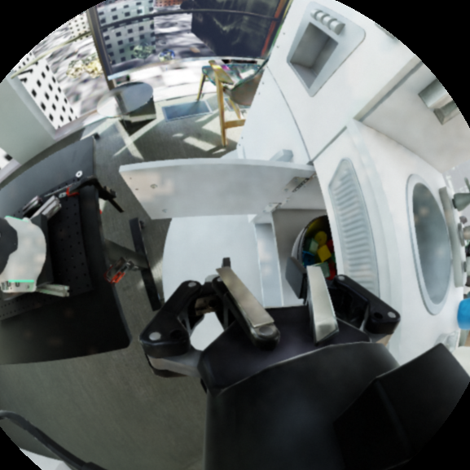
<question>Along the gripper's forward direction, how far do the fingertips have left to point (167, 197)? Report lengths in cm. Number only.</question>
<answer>12.1</answer>
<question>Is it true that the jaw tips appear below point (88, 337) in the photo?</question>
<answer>no</answer>
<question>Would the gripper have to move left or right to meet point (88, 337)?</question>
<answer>left</answer>
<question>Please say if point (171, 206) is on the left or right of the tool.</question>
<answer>left</answer>
